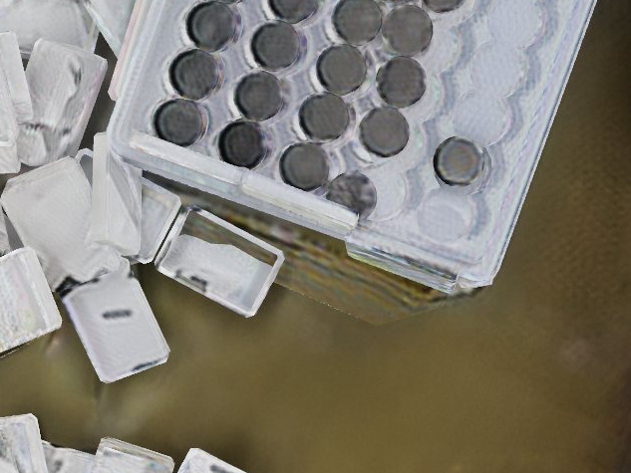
**Question:** If I'm looking through this camera, how far away is the white plastic case near (57,196)?
**Answer:** 26.7 cm

**Question:** Where along the depth axis is pixel (190,3), counting from the camera?
**Answer:** 27.4 cm

**Question:** How far apart are the round button battery near (457,156) and the white plastic case near (57,196) in real space, point to point?
**Answer:** 9.0 cm

**Question:** Roughly how far is pixel (200,113) from pixel (190,3) in the actual scene?
**Answer:** 2.5 cm

**Question:** distance camera the round button battery near (457,156)
**Answer:** 27.1 cm

**Question:** What's the range from the camera to pixel (491,23)?
**Answer:** 27.5 cm

